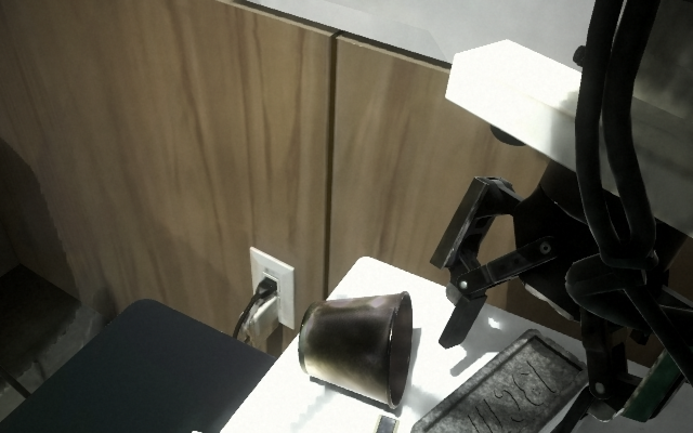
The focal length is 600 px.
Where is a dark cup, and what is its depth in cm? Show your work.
Location: (373, 346)
Edges: (355, 297), (355, 392)
Size in pixels = 392 − 297 = 95 px
Physical size ≈ 5.8 cm
Distance = focal length × physical size / size in pixels = 600 × 5.8 / 95 = 36.6 cm
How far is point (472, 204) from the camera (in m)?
0.340
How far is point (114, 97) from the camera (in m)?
0.901
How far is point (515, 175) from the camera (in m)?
0.595
